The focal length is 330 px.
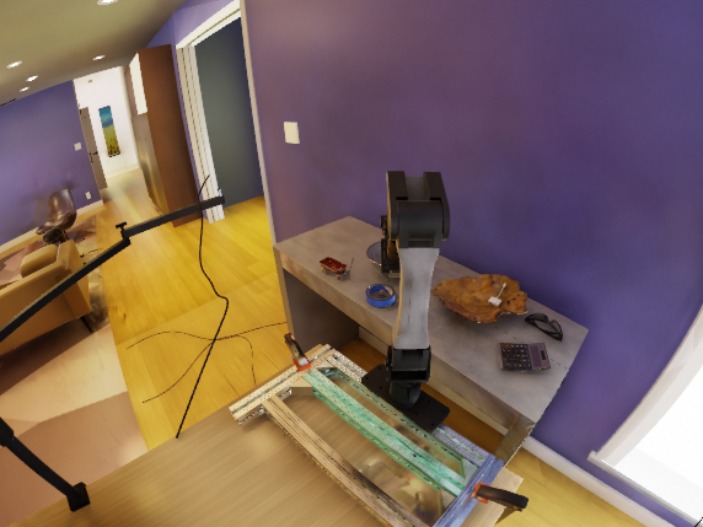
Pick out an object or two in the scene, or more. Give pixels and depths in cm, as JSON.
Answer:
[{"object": "wooden plate", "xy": [467, 292], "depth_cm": 105.5}, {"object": "grey calculator", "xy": [514, 351], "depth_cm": 81.9}]

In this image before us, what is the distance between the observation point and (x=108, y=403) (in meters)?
1.465

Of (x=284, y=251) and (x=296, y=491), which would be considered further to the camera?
(x=284, y=251)

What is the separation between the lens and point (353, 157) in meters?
1.482

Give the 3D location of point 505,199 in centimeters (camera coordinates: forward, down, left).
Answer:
(101.5, -21.2, -51.2)

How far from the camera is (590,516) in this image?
89.0cm

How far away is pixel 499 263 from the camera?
1.124m

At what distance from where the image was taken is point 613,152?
0.684m

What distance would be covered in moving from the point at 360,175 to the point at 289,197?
698mm

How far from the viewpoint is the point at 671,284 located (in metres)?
0.649

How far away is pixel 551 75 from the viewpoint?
2.384 ft

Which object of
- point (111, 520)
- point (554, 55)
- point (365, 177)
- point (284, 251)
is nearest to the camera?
point (111, 520)

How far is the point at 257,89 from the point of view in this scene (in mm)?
1827

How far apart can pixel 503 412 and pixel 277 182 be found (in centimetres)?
184.8

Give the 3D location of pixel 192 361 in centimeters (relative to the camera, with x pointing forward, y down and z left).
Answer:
(182.7, 60.5, 97.2)

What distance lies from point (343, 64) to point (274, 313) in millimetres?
1622

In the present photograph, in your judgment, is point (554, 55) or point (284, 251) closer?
point (554, 55)

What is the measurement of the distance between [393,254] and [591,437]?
113.4 cm
